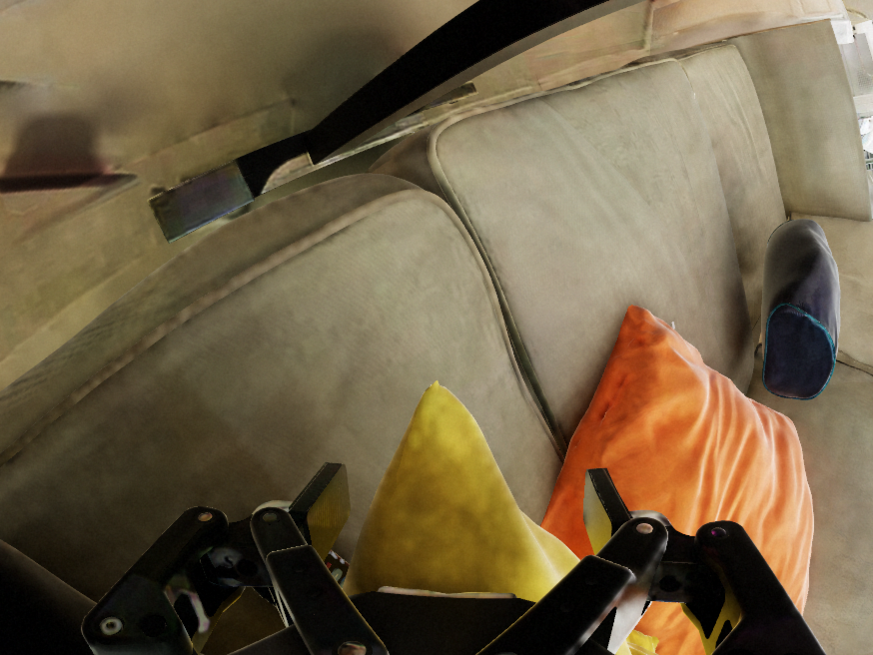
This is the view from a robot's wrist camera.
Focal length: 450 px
how far should the hand go to the side and up or down to be in front of the surface at column 601, row 247
(in centimetres) Leave out the unit. Positive means left and up. -> -11.4, +9.3
how far should the hand go to the side and up or down to be in front of the surface at column 235, row 303
(in centimetres) Leave out the unit. Use signs: + is left and up. -> +12.9, +5.8
Teleop check — nudging the hand 15 cm forward, would it still be short of the surface at column 235, row 303? -> no
